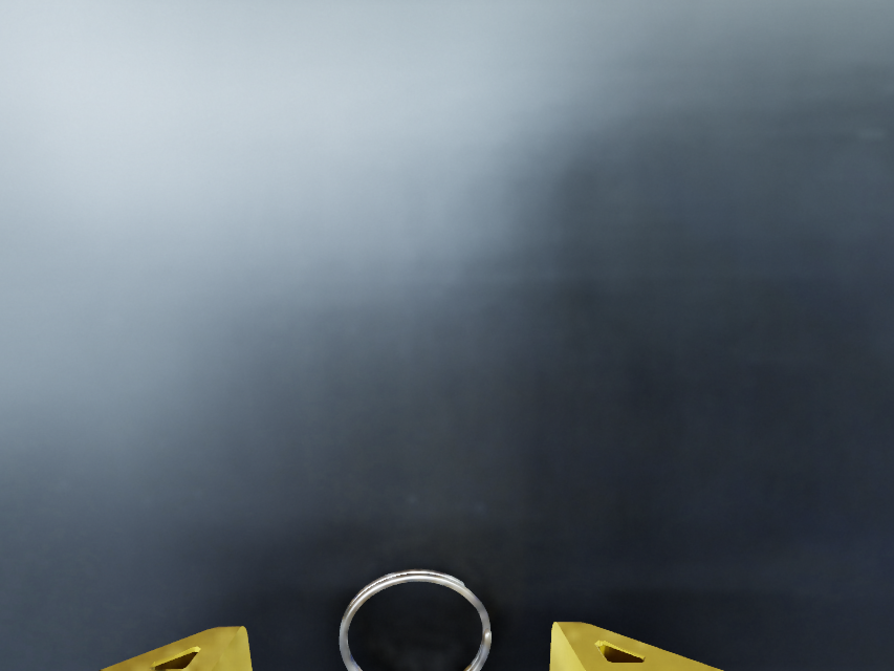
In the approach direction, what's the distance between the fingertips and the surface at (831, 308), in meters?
Estimated 0.018 m.
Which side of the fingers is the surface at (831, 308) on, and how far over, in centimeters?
Estimate: 7.0 cm to the right.
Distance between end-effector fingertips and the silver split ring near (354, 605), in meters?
I estimate 0.013 m.
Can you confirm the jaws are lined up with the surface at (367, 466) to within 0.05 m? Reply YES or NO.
YES
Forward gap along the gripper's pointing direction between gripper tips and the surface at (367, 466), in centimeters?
Estimated 1.7 cm.
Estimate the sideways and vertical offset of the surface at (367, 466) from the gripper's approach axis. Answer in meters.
Move 0.006 m to the left and 0.022 m up.
